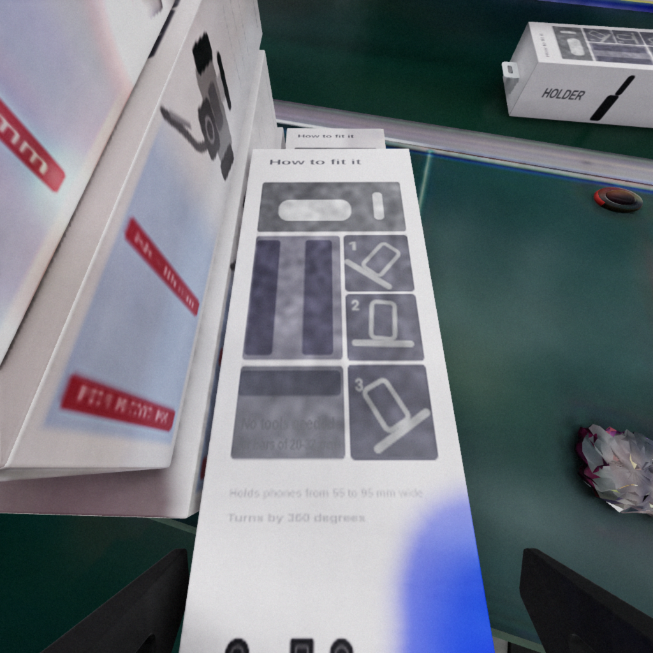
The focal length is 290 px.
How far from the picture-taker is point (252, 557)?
65mm

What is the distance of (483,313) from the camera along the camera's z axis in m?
0.18

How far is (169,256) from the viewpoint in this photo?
0.07 metres

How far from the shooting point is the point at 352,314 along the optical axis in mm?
88

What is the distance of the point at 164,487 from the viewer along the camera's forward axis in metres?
0.07

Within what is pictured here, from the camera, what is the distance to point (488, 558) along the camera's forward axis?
0.13 meters

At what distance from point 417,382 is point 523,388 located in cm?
11.9

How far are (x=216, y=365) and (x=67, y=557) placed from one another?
1.02m

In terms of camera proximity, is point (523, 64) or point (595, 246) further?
point (523, 64)

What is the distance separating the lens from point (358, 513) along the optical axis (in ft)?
0.22

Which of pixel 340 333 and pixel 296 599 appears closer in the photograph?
pixel 296 599

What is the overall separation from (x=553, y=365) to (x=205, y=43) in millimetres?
215

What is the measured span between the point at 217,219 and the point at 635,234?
0.28 meters

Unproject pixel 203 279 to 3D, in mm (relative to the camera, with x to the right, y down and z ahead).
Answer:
(-38, -14, 88)

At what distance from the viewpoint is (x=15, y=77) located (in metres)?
0.04

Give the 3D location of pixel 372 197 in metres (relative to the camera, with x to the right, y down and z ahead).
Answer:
(0.017, -0.048, 0.108)

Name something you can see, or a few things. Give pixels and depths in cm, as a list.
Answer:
- white box (312, 310): 8.9 cm
- crumpled scrap (604, 454): 13.8 cm

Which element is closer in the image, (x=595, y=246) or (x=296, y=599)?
(x=296, y=599)
